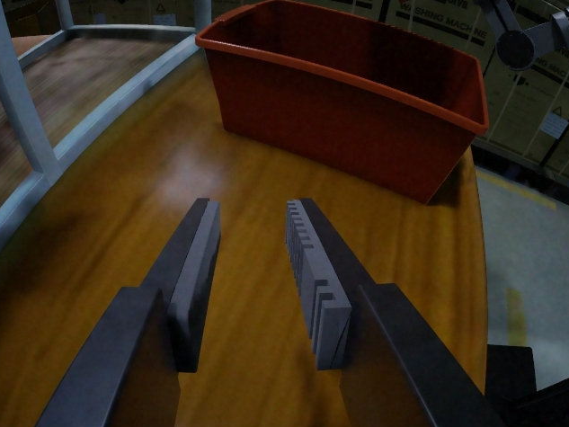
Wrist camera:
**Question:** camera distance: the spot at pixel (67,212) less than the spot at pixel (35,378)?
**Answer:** No

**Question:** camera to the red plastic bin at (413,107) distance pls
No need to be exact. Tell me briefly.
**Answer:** Close to 30 cm.

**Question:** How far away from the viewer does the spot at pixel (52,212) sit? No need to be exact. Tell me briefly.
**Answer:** It's about 33 cm away.

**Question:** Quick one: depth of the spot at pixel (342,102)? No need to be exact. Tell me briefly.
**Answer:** Estimated at 33 cm.

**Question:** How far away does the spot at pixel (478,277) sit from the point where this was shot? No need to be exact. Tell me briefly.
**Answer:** Somewhere near 33 cm.

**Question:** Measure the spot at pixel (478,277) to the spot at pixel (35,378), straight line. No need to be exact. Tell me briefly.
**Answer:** Close to 45 cm.

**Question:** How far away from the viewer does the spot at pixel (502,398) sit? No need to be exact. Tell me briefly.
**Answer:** It's about 69 cm away.

